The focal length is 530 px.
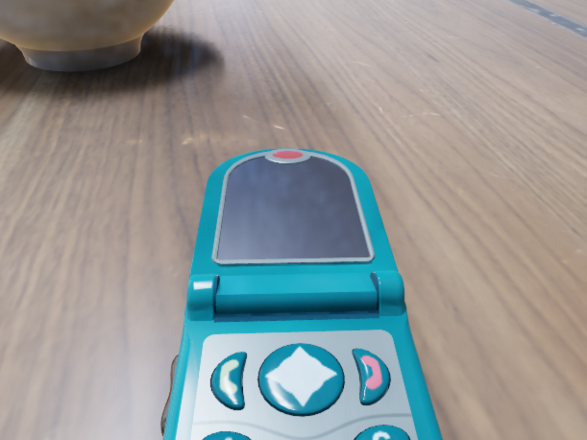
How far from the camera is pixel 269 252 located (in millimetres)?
137

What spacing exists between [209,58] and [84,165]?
0.425 feet

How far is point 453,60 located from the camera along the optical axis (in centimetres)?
31.5

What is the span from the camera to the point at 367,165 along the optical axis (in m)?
0.211

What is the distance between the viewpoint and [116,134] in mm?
230

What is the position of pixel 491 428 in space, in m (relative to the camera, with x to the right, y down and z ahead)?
(0.044, 0.046, 0.118)

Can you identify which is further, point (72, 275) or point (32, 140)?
point (32, 140)

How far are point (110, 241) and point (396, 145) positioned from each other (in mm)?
123

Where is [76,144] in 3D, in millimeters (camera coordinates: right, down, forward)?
(-90, -31, 221)

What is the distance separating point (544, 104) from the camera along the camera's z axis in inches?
10.39

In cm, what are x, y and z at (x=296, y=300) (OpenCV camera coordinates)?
(0.1, 1.8, 12.0)

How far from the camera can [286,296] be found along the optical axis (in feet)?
0.395

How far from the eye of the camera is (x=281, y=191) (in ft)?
0.535

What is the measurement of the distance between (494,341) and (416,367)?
3.9 cm

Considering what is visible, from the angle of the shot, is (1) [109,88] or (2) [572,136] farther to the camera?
(1) [109,88]

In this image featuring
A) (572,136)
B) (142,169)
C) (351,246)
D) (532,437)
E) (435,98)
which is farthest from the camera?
(435,98)

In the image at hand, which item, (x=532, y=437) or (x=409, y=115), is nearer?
(x=532, y=437)

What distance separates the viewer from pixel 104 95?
26.2 centimetres

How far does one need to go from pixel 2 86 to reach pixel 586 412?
11.12 inches

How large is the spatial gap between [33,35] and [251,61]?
0.369 ft

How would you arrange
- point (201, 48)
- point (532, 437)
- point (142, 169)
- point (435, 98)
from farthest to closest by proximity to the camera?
point (201, 48) > point (435, 98) > point (142, 169) > point (532, 437)

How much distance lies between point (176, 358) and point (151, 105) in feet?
0.540

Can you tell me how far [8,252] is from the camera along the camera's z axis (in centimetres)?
16.5
